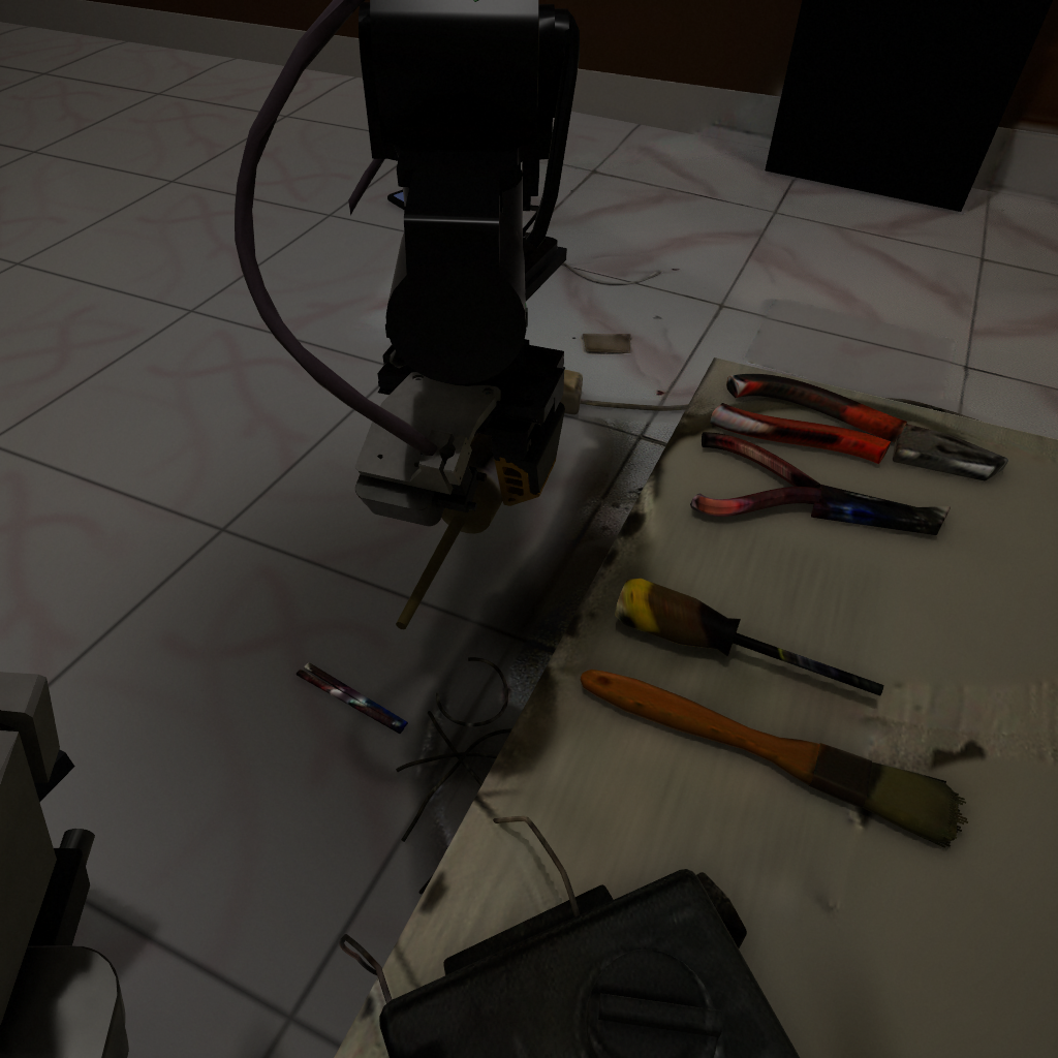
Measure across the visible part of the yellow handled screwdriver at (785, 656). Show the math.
Physical size ≈ 14.2 cm
Opposite edges: (619, 596), (882, 692)
Size in the image = √((882 − 619)² + (692 − 596)²) = 280 px
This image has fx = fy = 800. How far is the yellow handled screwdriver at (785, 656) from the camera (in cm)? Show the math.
Depth = focal length × physical size ÷ size in the image = 800 × 14.2 ÷ 280 = 40.6 cm
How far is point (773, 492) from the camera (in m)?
0.521
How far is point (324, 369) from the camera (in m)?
0.335
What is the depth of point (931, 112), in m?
1.235
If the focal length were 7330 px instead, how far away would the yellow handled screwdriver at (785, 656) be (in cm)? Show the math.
Depth = focal length × physical size ÷ size in the image = 7330 × 14.2 ÷ 280 = 371.7 cm
